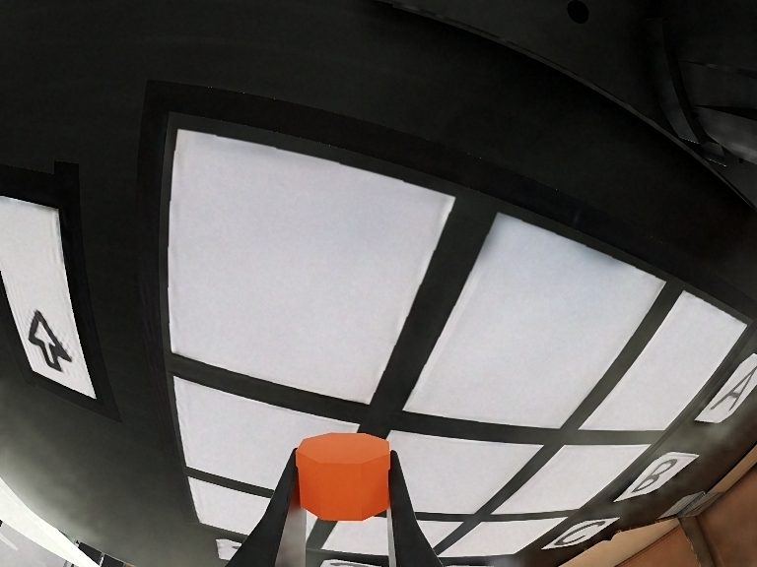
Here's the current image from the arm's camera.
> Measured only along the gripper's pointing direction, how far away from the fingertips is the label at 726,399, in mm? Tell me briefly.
Still 39 millimeters.
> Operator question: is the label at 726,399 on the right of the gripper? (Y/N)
Y.
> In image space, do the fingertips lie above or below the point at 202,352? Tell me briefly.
In the picture, the fingertips are below the point at 202,352.
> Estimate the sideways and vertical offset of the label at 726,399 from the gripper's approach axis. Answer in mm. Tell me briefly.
Shift 253 millimeters right and 44 millimeters down.
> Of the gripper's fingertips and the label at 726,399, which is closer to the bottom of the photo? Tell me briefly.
The gripper's fingertips are nearer the bottom of the photo than the label at 726,399.
